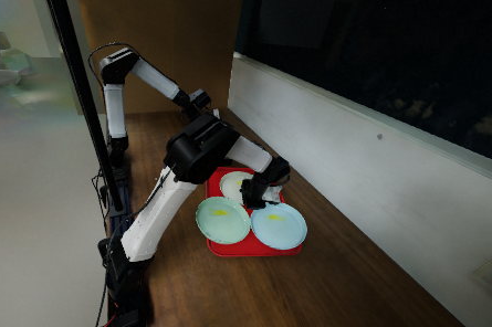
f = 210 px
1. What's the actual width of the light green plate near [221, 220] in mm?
~182 millimeters.
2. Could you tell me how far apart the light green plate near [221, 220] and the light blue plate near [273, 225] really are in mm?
~178 millimeters.
